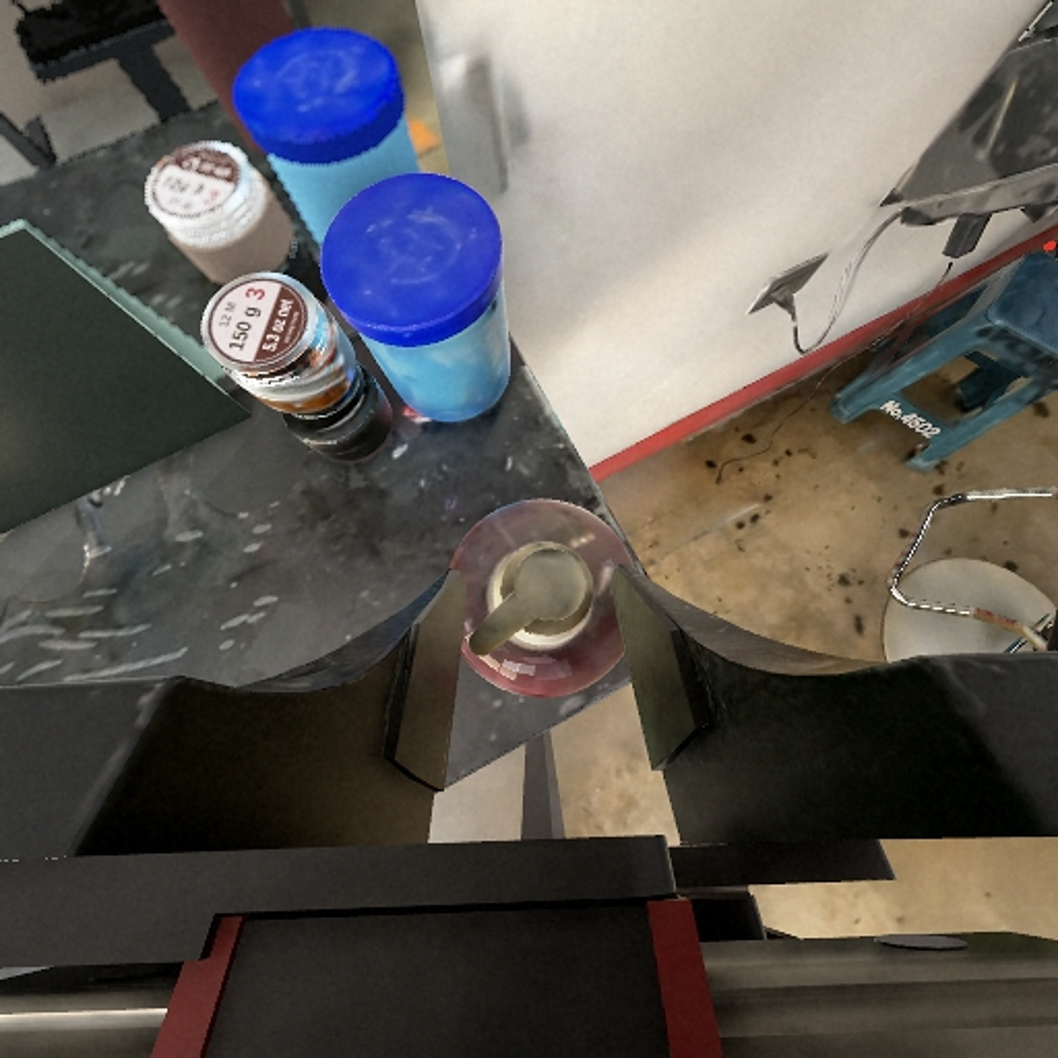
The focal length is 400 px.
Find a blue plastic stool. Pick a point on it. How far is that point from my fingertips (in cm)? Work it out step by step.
Where the fingertips would meet: at (536, 565), depth: about 14.2 cm
Blue plastic stool: at (1028, 331), depth: about 99.9 cm
Forward = object depth - fingertip depth = 99.9 - 14.2 = 85.7 cm
Right of the fingertips: about 125.2 cm
Down from the fingertips: about -50.9 cm
Total distance = sqrt(forward^2 + right^2 + down^2) = sqrt(85.7^2 + 125.2^2 + (-50.9)^2) = 160.0 cm
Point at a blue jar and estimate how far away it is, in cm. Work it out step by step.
Location: (484, 360)
Edges: (392, 384), (508, 342)
Size in pixels = sqrt((508 - 392)^2 + (384 - 342)^2) = 123 px
True size: about 9.5 cm
Depth = focal length * true size / size in pixels = 400 * 9.5 / 123 = 30.9 cm
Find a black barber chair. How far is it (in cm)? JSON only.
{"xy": [1030, 631], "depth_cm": 82.0}
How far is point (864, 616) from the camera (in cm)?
129.7
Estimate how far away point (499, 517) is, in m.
0.19
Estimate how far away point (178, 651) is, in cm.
32.3
